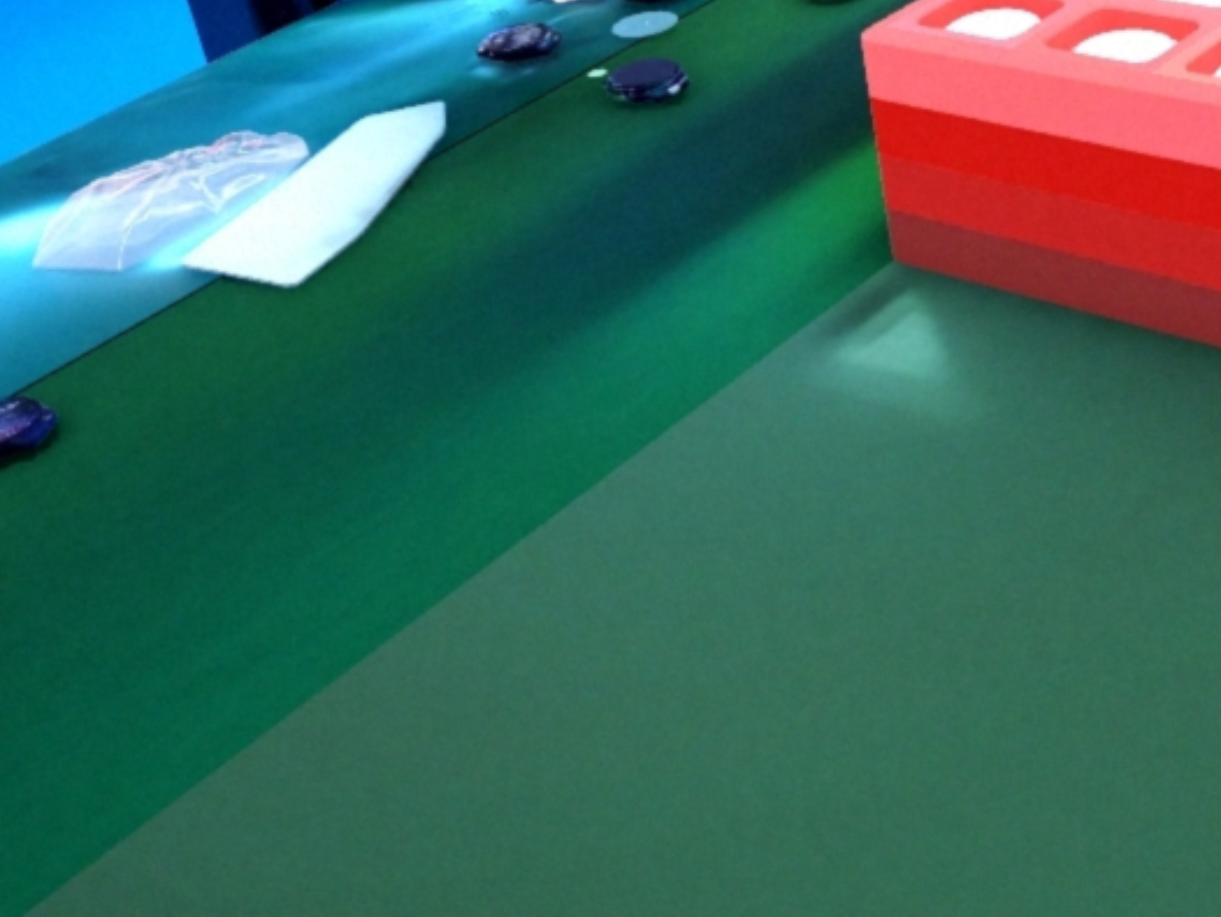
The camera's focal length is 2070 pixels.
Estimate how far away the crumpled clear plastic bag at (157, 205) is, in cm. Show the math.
True span ≈ 16.9 cm
Opposite edges: (34, 255), (306, 146)
Apparent span = sqrt((306 - 34)^2 + (255 - 146)^2) = 293 px
Depth = focal length * true span / apparent span = 2070 * 16.9 / 293 = 119.4 cm
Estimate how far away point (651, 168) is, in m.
1.166
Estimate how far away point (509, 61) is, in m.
1.328
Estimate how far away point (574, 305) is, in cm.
103.7
